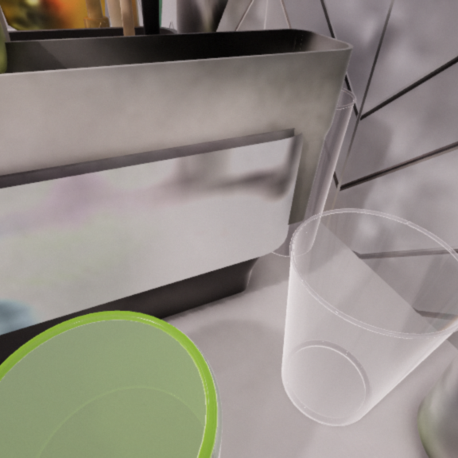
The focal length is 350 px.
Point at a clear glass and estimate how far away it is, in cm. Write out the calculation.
Location: (382, 265)
Opposite edges: (282, 364), (430, 232)
Apparent span = √((430 − 282)² + (364 − 232)²) = 198 px
True span ≈ 9.9 cm
Depth = focal length × true span / apparent span = 350 × 9.9 / 198 = 17.5 cm
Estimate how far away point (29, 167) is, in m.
0.128
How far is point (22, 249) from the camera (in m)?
0.142
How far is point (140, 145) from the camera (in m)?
0.140
